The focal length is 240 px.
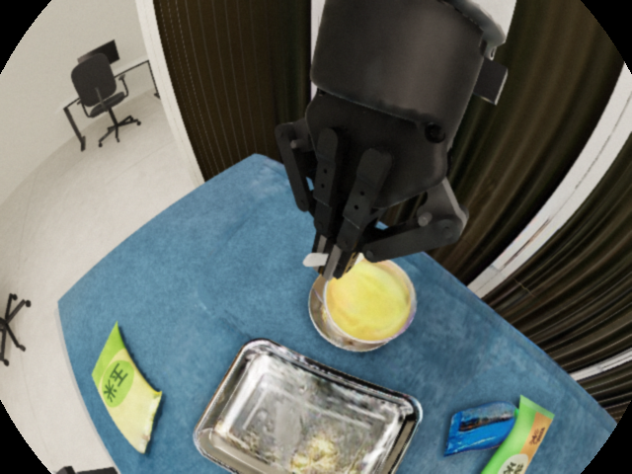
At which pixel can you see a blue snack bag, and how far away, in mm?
(493, 420), 206 mm

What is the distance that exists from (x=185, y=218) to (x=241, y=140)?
375 mm

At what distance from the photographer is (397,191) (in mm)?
109

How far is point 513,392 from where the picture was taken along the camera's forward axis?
24.6 centimetres

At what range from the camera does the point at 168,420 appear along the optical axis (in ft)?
0.76

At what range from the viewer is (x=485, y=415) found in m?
0.21

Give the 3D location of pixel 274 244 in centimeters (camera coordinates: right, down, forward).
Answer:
(-7.1, 1.3, 41.3)

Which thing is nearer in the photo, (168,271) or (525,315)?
(168,271)

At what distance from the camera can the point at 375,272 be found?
325 millimetres

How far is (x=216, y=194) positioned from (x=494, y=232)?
62.1 centimetres

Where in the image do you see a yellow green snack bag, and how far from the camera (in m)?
[129, 410], 0.209 m

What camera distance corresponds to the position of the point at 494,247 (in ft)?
1.53

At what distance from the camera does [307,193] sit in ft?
0.50

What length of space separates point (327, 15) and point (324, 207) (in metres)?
0.10

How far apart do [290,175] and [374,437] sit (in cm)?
32.5

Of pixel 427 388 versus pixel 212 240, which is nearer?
pixel 427 388

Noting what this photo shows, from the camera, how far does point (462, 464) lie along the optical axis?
0.19m

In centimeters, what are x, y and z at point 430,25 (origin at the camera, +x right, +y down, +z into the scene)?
(3.6, -6.7, 5.1)

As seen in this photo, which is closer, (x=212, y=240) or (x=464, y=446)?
(x=464, y=446)
